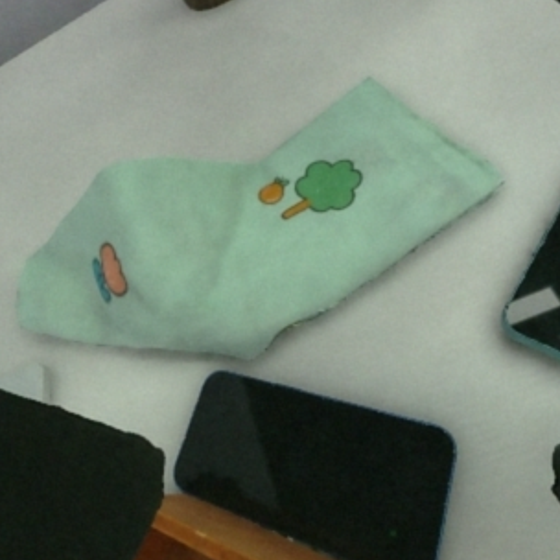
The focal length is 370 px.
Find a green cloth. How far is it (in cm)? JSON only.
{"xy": [223, 247], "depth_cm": 25.6}
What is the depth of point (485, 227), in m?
0.222
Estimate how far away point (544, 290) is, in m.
0.187
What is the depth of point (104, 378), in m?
0.266
